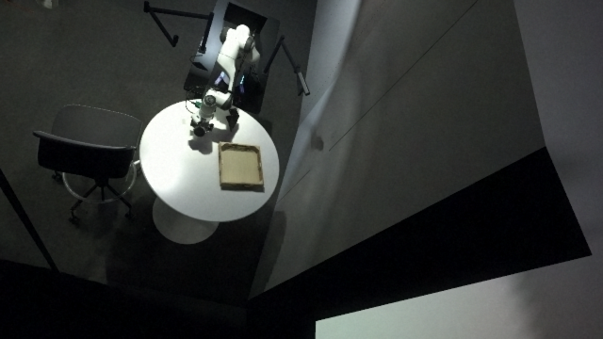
The chair located at (88, 155) and the surface at (120, 222): which one is nearer to the camera? Tell me briefly. Answer: The chair located at (88, 155), by the look of it.
Depth to the light wooden crate located at (245, 156), please. Tell me briefly. Answer: 2.46 meters or so.
the depth at the surface at (403, 65)? Tell me briefly. Answer: Close to 2.06 meters.
